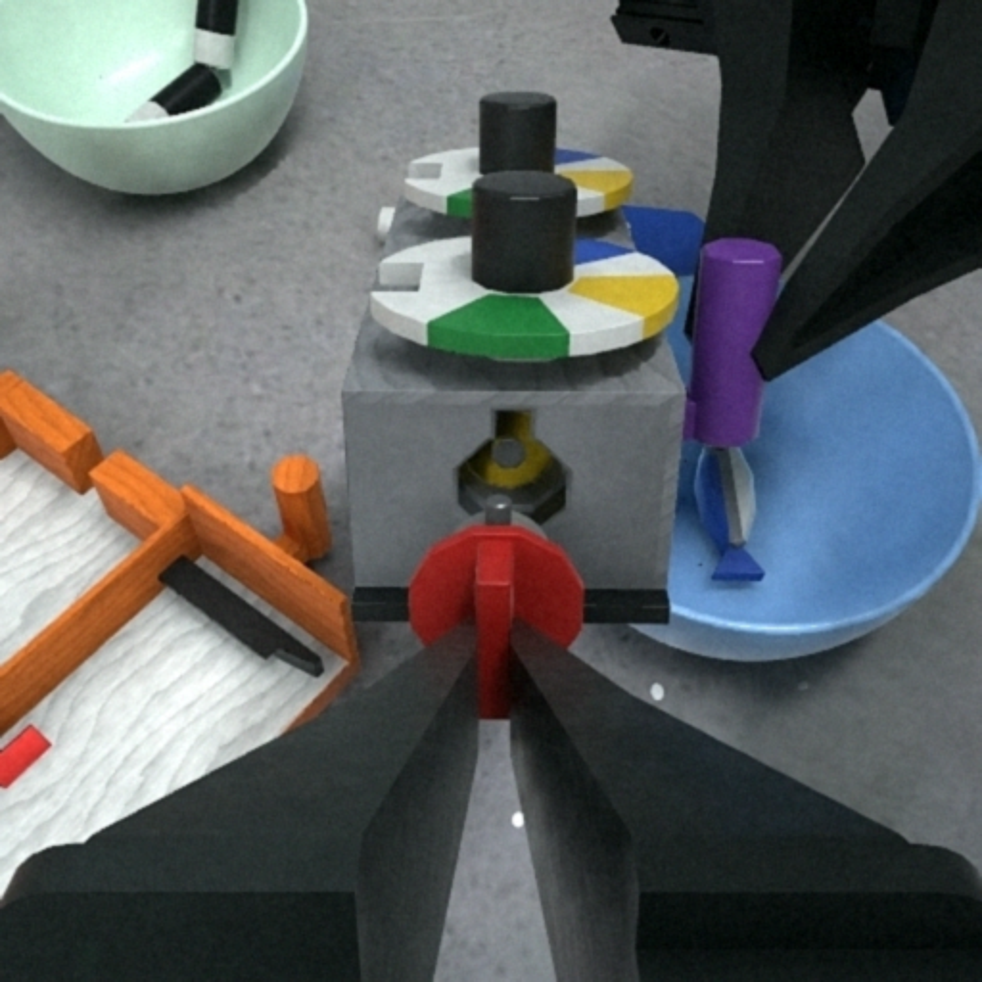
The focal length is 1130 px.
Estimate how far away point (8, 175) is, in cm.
46.5
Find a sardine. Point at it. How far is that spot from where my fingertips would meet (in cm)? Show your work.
Where the fingertips would meet: pixel (493, 635), depth: about 16.5 cm
Sardine: pixel (733, 493), depth: about 34.8 cm
Forward = object depth - fingertip depth = 34.8 - 16.5 = 18.3 cm
Right of the fingertips: about 7.4 cm
Down from the fingertips: about -2.0 cm
Distance = sqrt(forward^2 + right^2 + down^2) = sqrt(18.3^2 + 7.4^2 + (-2.0)^2) = 19.8 cm
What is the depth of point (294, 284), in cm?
42.8
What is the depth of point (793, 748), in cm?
31.9
